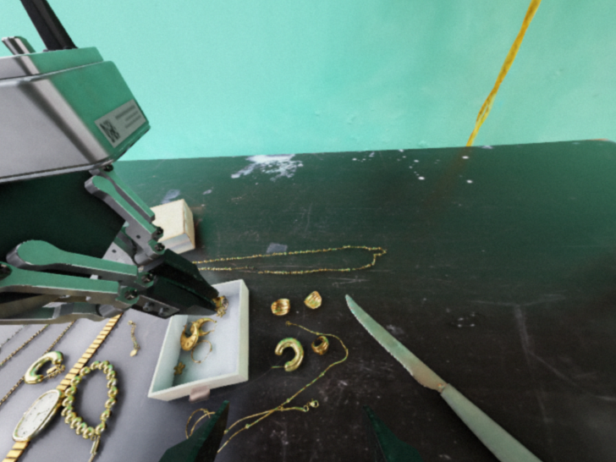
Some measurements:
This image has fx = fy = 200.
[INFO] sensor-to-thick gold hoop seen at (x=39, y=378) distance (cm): 16.6
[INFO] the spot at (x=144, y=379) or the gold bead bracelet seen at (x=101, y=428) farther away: spot at (x=144, y=379)
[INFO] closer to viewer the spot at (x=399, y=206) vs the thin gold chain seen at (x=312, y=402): thin gold chain seen at (x=312, y=402)
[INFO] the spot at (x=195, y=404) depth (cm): 15.4
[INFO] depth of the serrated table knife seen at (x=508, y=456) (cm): 12.4
